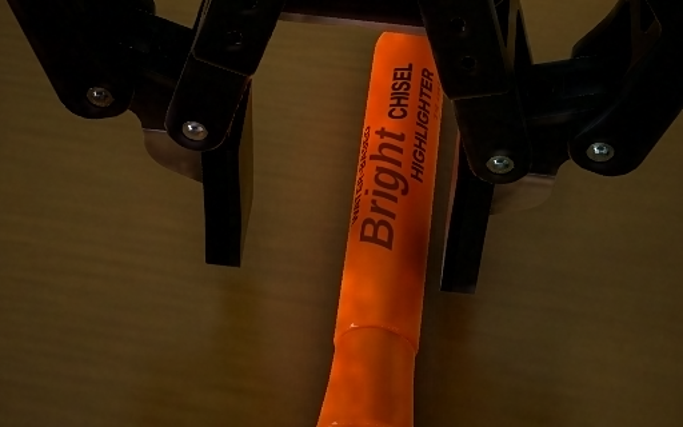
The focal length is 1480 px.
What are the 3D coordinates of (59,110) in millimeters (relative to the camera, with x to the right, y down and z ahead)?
(-70, -26, 368)

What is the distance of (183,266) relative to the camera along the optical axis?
13.26 inches

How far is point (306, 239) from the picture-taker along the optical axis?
0.342 meters

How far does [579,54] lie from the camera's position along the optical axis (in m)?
0.288

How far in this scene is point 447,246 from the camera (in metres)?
0.304

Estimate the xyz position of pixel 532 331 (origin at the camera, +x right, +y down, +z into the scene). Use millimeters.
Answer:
(42, 26, 326)

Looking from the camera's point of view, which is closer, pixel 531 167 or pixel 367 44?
pixel 531 167

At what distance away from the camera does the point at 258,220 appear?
0.346 m

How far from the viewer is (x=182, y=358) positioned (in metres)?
0.320

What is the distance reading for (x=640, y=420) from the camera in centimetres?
31.1

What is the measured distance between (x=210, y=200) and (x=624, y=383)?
97 millimetres

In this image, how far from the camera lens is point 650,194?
353mm

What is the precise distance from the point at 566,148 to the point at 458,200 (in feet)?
0.079

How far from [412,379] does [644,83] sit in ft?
0.265

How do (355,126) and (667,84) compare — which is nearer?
(667,84)

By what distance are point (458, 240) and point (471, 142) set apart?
3.2 centimetres
